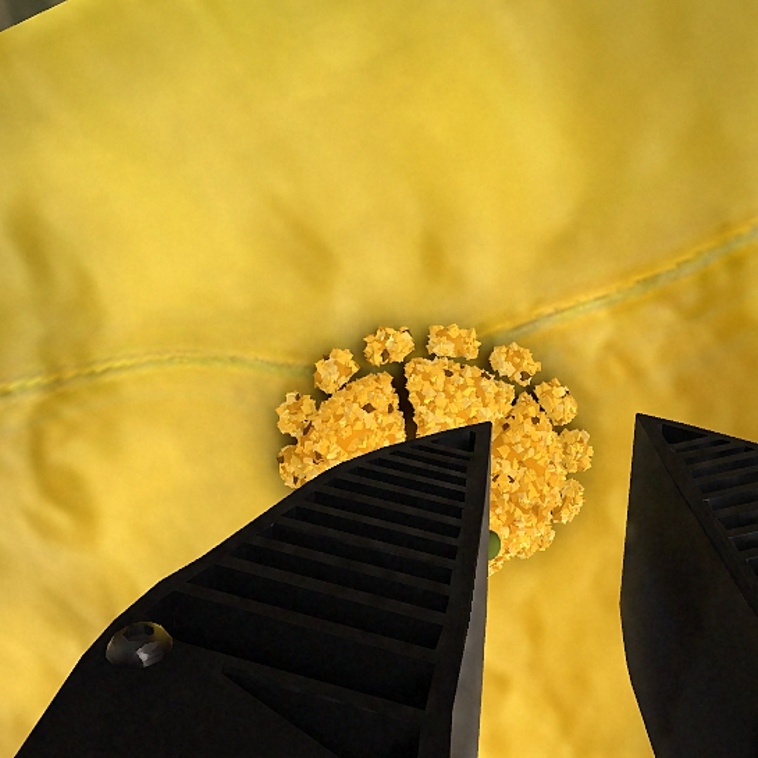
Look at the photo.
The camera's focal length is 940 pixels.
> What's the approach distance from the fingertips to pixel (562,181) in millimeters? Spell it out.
eighty-six millimetres
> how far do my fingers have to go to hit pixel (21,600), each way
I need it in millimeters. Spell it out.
left one hundred seven millimetres; down sixty-one millimetres; forward eighty-seven millimetres
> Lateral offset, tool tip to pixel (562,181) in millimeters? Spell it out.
right seven millimetres
